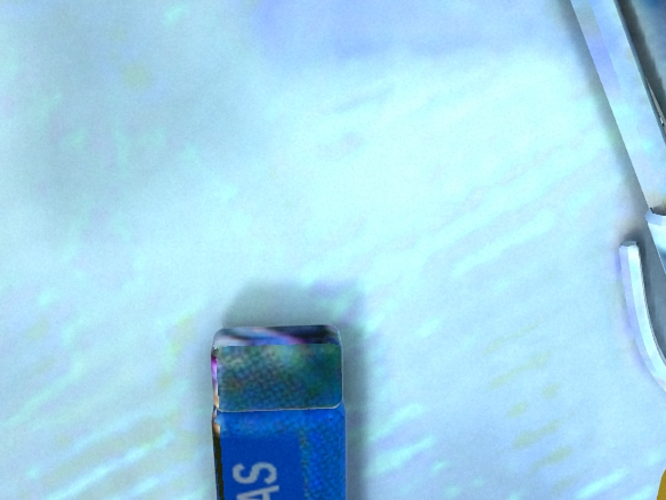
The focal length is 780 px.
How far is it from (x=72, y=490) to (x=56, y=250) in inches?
1.74

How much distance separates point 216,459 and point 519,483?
55 millimetres

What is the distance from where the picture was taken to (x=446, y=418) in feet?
0.444

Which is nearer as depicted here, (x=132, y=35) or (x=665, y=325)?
(x=132, y=35)

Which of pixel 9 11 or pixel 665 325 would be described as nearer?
pixel 9 11

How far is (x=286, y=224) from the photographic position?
0.400 ft

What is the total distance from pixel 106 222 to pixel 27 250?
13 millimetres

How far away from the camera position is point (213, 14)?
0.111 meters

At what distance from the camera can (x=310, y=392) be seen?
0.121 meters

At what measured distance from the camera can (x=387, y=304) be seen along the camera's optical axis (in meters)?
0.128

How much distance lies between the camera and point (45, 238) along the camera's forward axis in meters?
0.120

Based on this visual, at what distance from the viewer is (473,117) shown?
0.388ft

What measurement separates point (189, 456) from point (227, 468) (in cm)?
1.3

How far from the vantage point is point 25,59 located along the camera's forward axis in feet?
0.365

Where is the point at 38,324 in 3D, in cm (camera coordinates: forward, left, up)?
(12.5, 4.7, -1.2)

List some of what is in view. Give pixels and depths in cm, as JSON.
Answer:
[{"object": "blue lighter", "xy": [290, 381], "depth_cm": 12.0}]

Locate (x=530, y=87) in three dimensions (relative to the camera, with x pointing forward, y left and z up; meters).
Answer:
(0.117, -0.029, 0.024)
